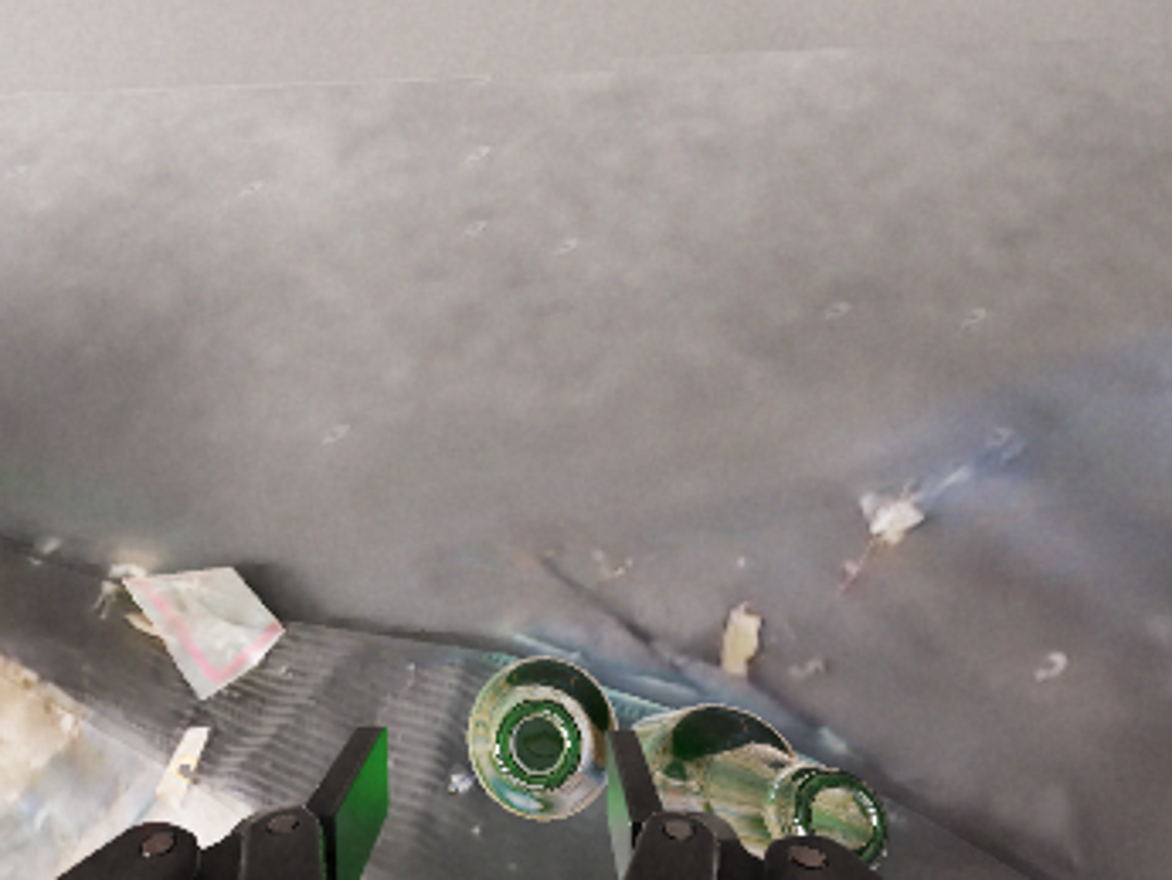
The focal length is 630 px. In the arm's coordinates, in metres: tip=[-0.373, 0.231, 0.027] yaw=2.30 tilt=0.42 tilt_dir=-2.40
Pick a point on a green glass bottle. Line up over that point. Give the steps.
Green glass bottle: pixel (558, 708)
Going straight down, the gripper lands at: (506, 753)
Error right in the image ≈ 0.015 m
Error up in the image ≈ 0.012 m
Image right, in the arm's axes = (cos(yaw), sin(yaw)) = (cos(2.30), sin(2.30)) = (-0.666, 0.746)
Image up, in the arm's axes = (-sin(yaw), cos(yaw)) = (-0.746, -0.666)
Move = error right * image right + error up * image up = 0.015 * (-0.666, 0.746) + 0.012 * (-0.746, -0.666) = (-0.019, 0.003) m
Goal = tip + move = (-0.373, 0.231) + (-0.019, 0.003) = (-0.392, 0.234) m
Distance to move = sqrt((-0.019)^2 + 0.003^2) = 0.019 m
Lined up to begin with (within 0.02 m)? 0.019 < 0.02, so yes
